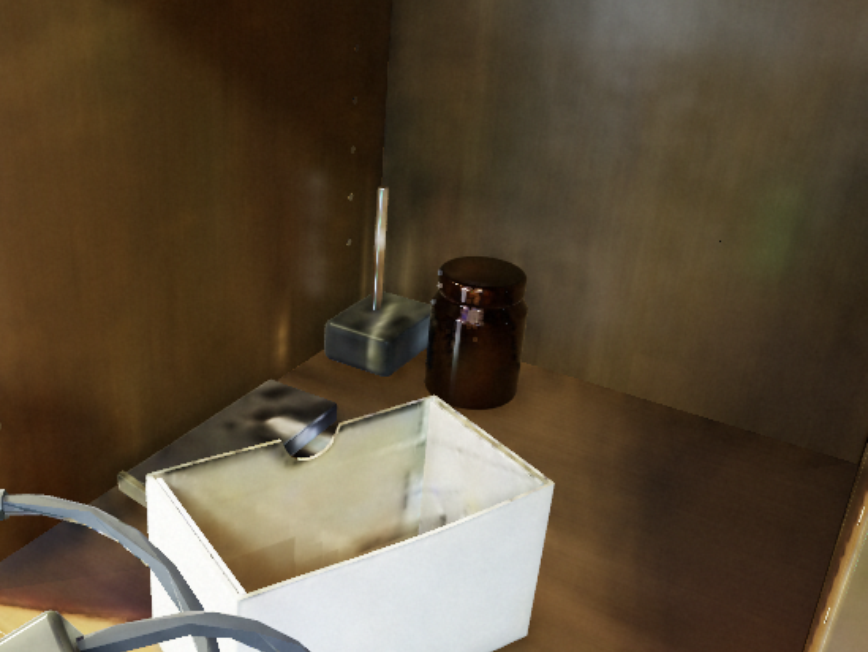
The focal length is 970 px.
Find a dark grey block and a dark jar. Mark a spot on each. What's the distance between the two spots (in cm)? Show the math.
Dark grey block: pixel (373, 348), depth ≈ 63.0 cm
Dark jar: pixel (489, 353), depth ≈ 58.7 cm
Gap in the image plane ≈ 6.9 cm
Depth gap = 63.0 − 58.7 = 4.3 cm
Distance = √(gap in the image plane² + depth gap²) = √(6.9² + 4.3²) = 8.1 cm
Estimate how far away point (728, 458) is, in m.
0.572
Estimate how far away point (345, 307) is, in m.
0.684
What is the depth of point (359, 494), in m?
0.449
